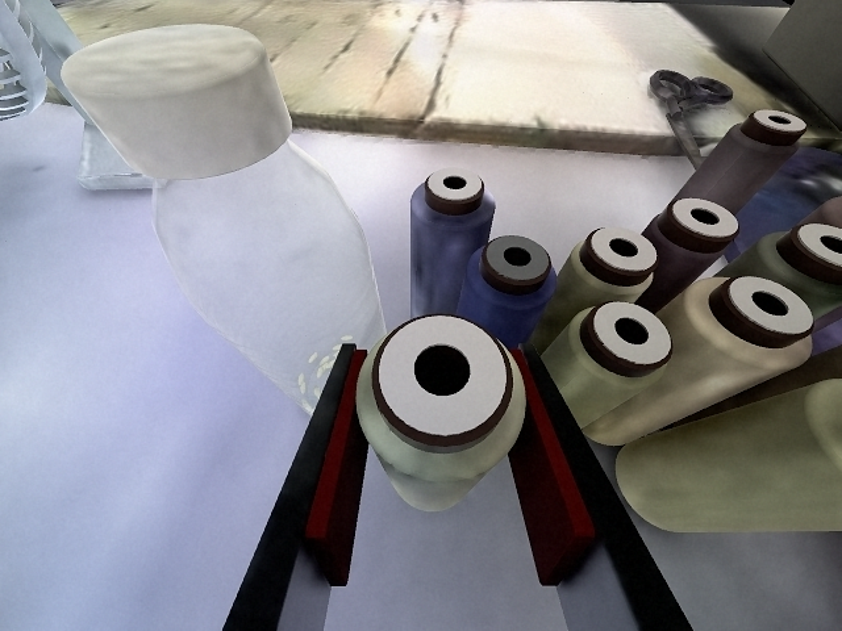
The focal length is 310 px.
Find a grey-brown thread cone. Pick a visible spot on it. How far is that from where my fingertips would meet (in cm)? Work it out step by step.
Where the fingertips would meet: pixel (436, 380), depth ~ 8.5 cm
Grey-brown thread cone: pixel (754, 147), depth ~ 16.8 cm
Forward = object depth - fingertip depth = 16.8 - 8.5 = 8.3 cm
Right of the fingertips ~ 17.9 cm
Down from the fingertips ~ -11.0 cm
Straight-line distance = sqrt(forward**2 + right**2 + down**2) = sqrt(8.3**2 + 17.9**2 + (-11.0)**2) = 22.6 cm
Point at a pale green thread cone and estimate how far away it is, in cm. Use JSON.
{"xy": [441, 405], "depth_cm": 5.3}
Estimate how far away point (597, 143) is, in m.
0.380
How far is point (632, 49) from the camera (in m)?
0.527
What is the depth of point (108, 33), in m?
0.576
